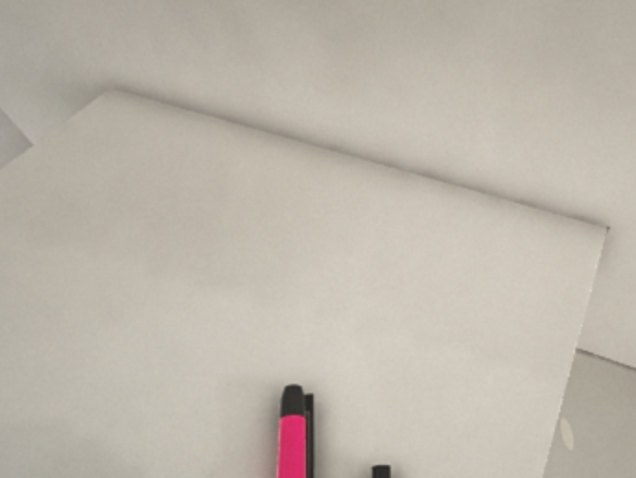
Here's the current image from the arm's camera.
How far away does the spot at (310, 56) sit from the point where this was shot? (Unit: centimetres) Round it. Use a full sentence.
In this image, the depth of the spot at (310, 56) is roughly 24 cm.

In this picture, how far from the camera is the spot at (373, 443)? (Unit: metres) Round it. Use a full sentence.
Looking through the camera, the spot at (373, 443) is about 0.16 m away.

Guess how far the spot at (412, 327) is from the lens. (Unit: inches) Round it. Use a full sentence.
The range from the camera to the spot at (412, 327) is 7 in.

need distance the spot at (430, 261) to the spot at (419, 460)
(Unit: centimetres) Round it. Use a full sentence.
The segment joining the spot at (430, 261) and the spot at (419, 460) has a length of 9 cm.

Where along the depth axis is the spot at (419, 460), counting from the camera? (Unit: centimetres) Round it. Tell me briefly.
The spot at (419, 460) is at a depth of 15 cm.

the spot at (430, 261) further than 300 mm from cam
no

